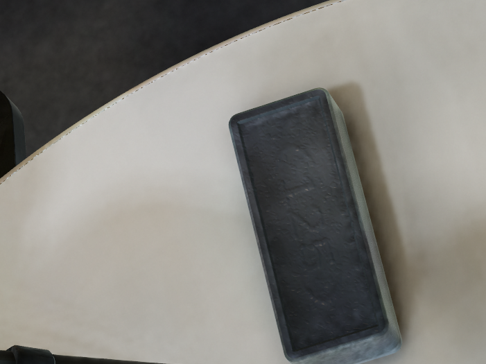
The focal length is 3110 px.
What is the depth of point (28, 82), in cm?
278.0
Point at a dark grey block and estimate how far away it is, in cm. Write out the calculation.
Pixel: (317, 303)
Opposite edges: (258, 247), (370, 217)
Size in the image = √((370 − 258)² + (247 − 217)²) = 116 px
Real size ≈ 5.4 cm
Distance from the camera = focal length × real size ÷ size in the image = 3110 × 5.4 ÷ 116 = 144.8 cm
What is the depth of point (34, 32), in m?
2.795
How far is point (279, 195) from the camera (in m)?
1.441
